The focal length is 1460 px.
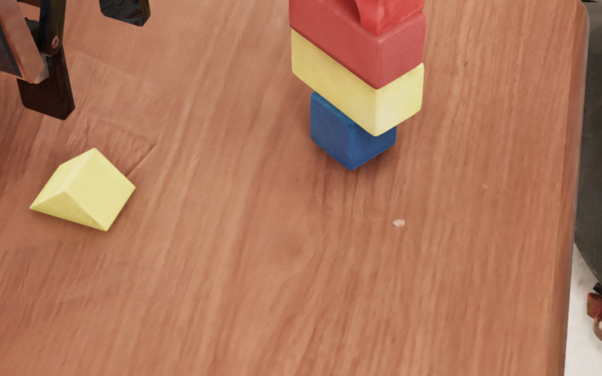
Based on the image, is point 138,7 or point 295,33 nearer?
point 138,7

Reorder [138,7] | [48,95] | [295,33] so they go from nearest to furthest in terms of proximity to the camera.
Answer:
[48,95]
[138,7]
[295,33]

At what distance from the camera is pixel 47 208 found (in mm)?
670

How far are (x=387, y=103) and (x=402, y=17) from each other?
0.044 m

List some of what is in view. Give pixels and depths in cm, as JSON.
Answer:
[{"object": "red block", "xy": [337, 9], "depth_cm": 63.4}, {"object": "yellow triangular block", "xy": [90, 200], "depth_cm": 66.4}, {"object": "blue block", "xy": [337, 142], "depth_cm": 68.6}]

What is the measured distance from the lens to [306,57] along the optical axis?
2.215 ft

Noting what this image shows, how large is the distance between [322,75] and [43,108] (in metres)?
0.138

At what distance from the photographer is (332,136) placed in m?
0.687

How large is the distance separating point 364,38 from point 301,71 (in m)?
0.065

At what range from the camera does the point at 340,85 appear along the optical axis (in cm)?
66.3

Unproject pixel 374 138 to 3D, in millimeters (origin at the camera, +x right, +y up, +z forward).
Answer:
(34, 23, 687)

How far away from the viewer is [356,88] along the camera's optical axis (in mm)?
653

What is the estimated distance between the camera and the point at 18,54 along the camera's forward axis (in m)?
0.533

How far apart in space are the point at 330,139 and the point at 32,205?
0.142 metres

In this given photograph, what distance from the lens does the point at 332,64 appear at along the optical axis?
660 millimetres

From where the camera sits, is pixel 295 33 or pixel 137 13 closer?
pixel 137 13

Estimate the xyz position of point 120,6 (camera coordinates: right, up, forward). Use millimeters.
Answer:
(-78, 79, 632)

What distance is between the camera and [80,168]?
66.6 centimetres
